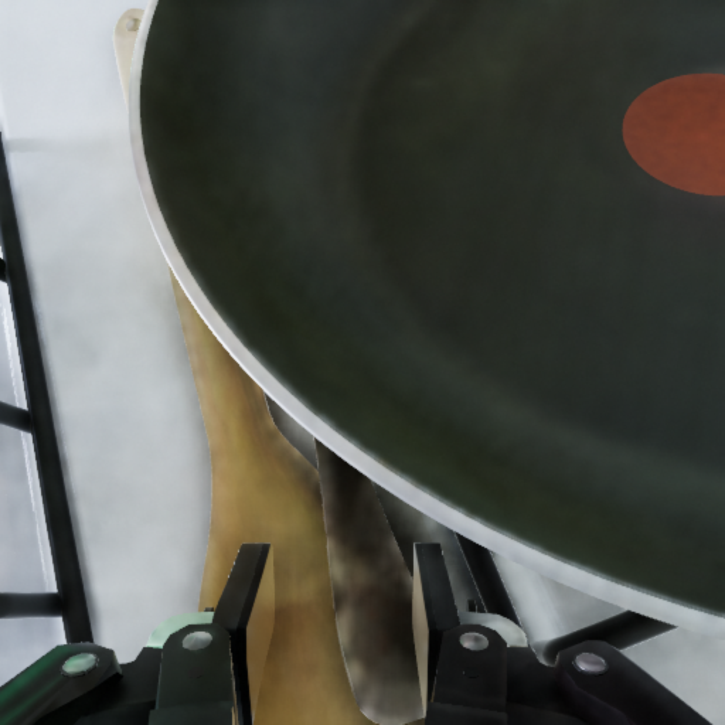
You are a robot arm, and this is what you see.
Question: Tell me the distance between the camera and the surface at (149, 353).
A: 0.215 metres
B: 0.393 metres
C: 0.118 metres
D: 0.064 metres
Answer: A

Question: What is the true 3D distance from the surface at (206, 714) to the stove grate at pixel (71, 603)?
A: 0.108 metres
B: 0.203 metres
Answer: A

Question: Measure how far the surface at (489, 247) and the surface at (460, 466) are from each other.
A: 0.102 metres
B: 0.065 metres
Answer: B

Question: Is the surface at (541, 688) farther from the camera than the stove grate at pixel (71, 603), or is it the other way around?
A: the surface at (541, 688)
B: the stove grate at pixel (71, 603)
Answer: B

